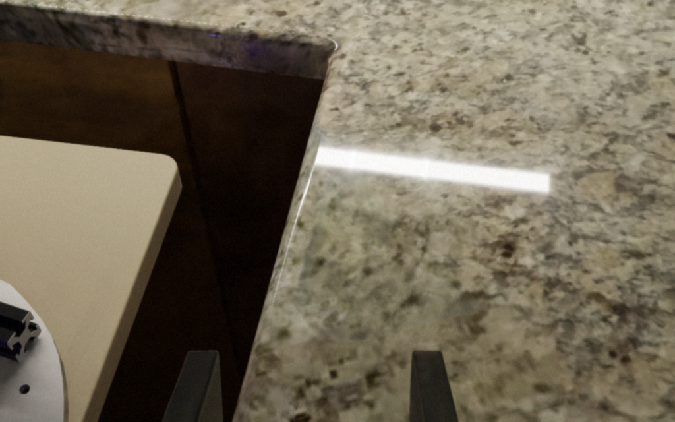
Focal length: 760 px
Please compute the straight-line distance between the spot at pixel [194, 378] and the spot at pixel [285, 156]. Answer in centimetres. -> 46.1 cm
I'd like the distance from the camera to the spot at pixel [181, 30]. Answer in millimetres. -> 505 mm
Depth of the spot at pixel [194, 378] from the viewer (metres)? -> 0.167 m
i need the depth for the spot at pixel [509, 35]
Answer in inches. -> 19.4 in
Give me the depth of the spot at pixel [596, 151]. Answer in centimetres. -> 42.5 cm
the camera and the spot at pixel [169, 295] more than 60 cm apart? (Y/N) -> Y
